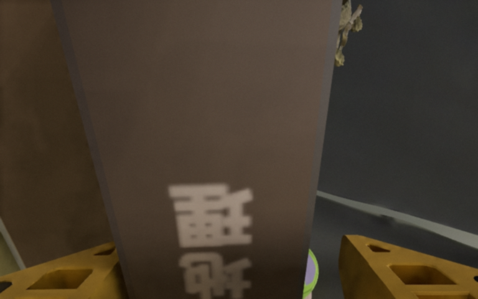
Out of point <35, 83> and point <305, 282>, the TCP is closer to point <35, 83>.
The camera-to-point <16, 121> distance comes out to 13.3 centimeters.
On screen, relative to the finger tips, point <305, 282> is lower.
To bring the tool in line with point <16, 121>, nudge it left.
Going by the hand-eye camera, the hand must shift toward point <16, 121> up.
